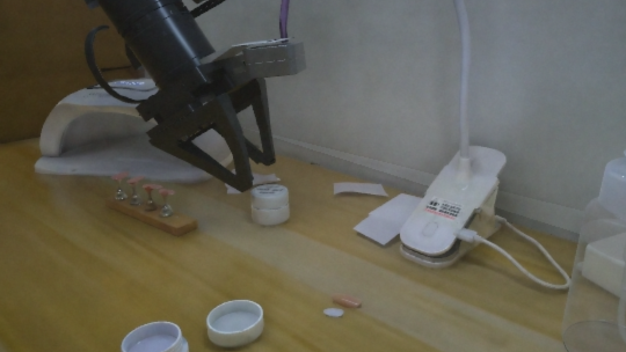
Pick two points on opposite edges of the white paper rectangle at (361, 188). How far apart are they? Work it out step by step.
Real size ≈ 5.4 cm
Edge pixels: (333, 187), (384, 190)
Size in the image = √((384 - 333)² + (190 - 187)²) = 51 px
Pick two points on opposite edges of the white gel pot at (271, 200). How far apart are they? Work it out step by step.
Real size ≈ 3.4 cm
Edge pixels: (250, 196), (288, 196)
Size in the image = 288 - 250 = 38 px
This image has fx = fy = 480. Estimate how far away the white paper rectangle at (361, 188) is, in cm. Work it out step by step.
Distance from the camera = focal length × real size / size in the image = 480 × 5.4 / 51 = 50.8 cm
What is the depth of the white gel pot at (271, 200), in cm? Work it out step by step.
Distance from the camera = focal length × real size / size in the image = 480 × 3.4 / 38 = 42.9 cm
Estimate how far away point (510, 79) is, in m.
0.423
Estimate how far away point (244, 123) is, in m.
0.670
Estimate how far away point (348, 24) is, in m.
0.518
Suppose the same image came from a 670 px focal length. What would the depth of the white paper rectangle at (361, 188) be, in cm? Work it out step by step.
Distance from the camera = focal length × real size / size in the image = 670 × 5.4 / 51 = 70.9 cm
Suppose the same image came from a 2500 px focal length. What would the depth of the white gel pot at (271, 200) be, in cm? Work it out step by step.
Distance from the camera = focal length × real size / size in the image = 2500 × 3.4 / 38 = 223.7 cm
